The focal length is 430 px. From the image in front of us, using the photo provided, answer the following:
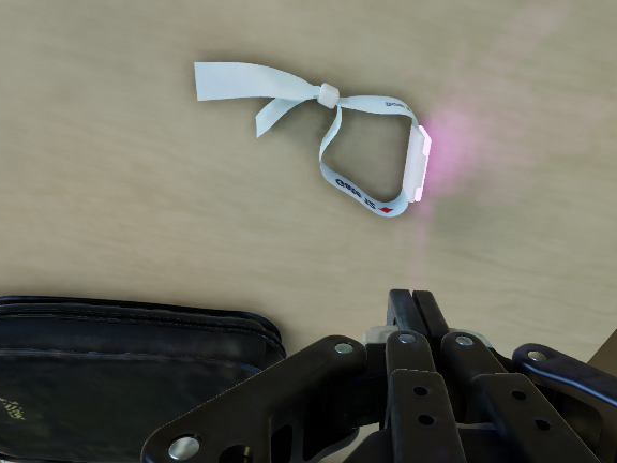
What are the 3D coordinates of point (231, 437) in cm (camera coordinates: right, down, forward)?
(-1.4, 3.9, 8.2)

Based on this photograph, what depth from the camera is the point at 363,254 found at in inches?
11.91

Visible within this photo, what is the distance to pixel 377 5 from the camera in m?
0.218

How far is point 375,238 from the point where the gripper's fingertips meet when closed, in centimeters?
13.4

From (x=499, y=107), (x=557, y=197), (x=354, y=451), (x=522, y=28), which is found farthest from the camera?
(x=557, y=197)

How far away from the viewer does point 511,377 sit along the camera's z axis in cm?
9.3

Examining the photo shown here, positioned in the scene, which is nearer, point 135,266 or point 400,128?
point 400,128

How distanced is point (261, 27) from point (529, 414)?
21.3 centimetres

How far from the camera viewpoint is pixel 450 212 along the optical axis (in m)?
0.283

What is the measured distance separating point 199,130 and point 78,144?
71 mm

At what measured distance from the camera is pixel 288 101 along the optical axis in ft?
0.766

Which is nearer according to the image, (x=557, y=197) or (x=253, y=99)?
(x=253, y=99)

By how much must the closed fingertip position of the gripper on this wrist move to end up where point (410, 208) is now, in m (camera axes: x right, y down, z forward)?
(0.030, -0.046, 0.117)

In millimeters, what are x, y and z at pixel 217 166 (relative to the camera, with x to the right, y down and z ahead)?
(-55, -40, 268)

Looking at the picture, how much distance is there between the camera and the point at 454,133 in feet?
0.830

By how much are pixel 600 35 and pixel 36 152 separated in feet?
1.069

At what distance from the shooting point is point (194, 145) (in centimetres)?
26.1

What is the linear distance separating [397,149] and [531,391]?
19.1 cm

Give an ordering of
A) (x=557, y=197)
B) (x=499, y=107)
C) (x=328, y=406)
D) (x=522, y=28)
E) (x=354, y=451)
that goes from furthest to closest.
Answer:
(x=557, y=197), (x=499, y=107), (x=522, y=28), (x=328, y=406), (x=354, y=451)

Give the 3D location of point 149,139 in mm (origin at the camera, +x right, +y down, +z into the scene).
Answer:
(-92, -54, 259)

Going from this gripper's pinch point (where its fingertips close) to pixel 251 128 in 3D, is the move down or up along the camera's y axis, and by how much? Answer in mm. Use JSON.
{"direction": "up", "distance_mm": 91}

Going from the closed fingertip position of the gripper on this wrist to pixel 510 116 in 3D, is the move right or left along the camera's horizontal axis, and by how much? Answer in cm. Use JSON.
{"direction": "right", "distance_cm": 8.2}

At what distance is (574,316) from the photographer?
1.097ft

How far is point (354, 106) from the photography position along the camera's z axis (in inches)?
8.95

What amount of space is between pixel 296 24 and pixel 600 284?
0.292 meters

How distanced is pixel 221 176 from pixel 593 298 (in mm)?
299

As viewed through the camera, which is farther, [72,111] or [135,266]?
[135,266]
